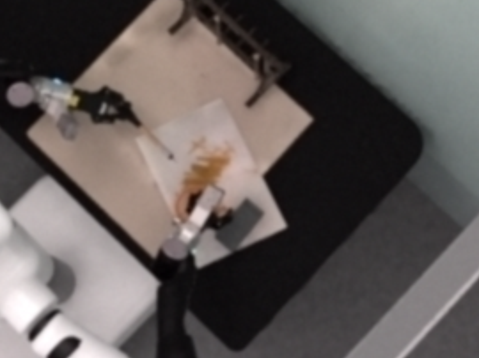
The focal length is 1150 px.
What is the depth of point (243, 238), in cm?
267.0
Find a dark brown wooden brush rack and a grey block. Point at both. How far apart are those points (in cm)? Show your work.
Dark brown wooden brush rack: pixel (268, 59), depth ≈ 240.9 cm
Grey block: pixel (242, 217), depth ≈ 267.6 cm
Offset in the image plane ≈ 35.7 cm
Depth offset = 267.6 - 240.9 = 26.7 cm
Total distance = √(offset in the image plane² + depth offset²) = √(35.7² + 26.7²) = 44.6 cm
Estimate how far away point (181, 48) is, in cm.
280.0
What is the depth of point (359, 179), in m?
2.716
